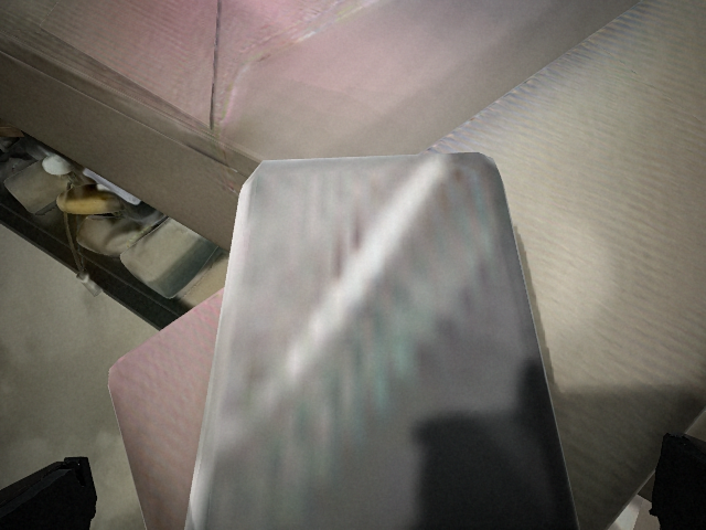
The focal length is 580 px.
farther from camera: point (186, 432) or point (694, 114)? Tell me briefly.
Point (694, 114) is further.
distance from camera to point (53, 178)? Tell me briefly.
105.0 centimetres.
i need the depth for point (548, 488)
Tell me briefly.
It's 10.1 centimetres away.
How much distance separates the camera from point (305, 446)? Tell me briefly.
It's about 10.7 centimetres away.
